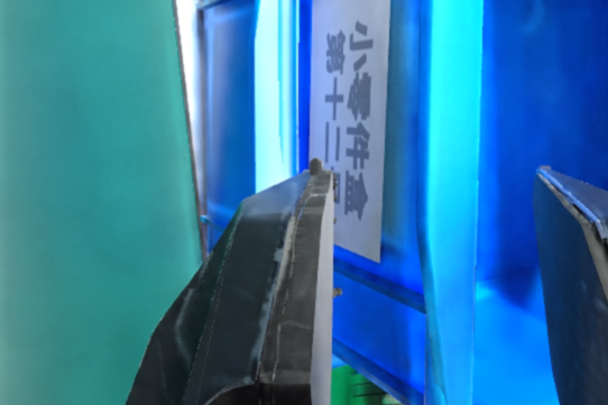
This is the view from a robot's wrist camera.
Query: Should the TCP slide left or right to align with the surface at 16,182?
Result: Left.
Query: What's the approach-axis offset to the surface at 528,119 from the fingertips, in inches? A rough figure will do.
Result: About 4 in.
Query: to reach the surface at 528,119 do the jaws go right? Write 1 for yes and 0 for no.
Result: 1
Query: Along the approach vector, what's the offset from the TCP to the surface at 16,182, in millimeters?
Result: About 53 mm.
